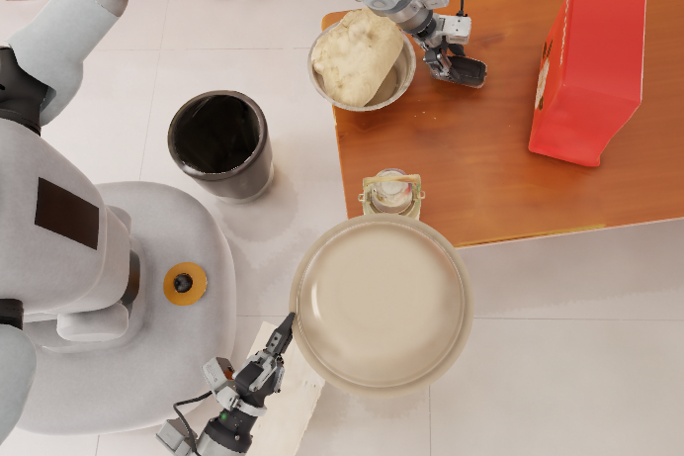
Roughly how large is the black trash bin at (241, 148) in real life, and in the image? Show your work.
Physical size ≈ 30.9 cm
Edges: (182, 105), (271, 180)
Size in the image = √((271 - 182)² + (180 - 105)²) = 116 px
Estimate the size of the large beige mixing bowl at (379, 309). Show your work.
Physical size ≈ 26.6 cm
Edges: (315, 371), (447, 240)
Size in the image = √((447 - 315)² + (371 - 240)²) = 186 px
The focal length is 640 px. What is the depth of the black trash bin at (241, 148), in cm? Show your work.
Depth = focal length × physical size / size in the image = 640 × 30.9 / 116 = 170.5 cm
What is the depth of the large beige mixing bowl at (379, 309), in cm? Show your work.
Depth = focal length × physical size / size in the image = 640 × 26.6 / 186 = 91.5 cm
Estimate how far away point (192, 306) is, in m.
1.366
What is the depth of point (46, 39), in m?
0.937
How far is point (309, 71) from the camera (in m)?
1.277
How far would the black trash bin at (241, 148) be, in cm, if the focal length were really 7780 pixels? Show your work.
Depth = focal length × physical size / size in the image = 7780 × 30.9 / 116 = 2072.4 cm
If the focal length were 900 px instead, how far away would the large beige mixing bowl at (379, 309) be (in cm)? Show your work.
Depth = focal length × physical size / size in the image = 900 × 26.6 / 186 = 128.7 cm
